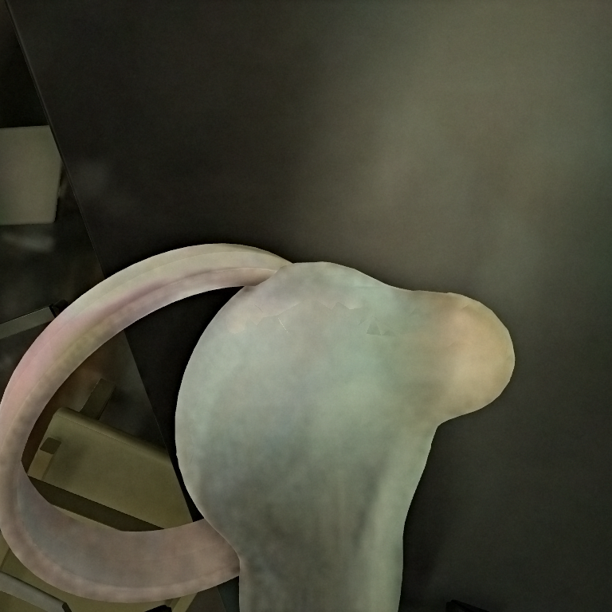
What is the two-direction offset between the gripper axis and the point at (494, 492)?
0.053 m right, 0.029 m up
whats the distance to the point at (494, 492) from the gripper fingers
0.062 m
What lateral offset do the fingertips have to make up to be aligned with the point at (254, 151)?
0.011 m left
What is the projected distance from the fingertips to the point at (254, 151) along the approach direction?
0.014 m
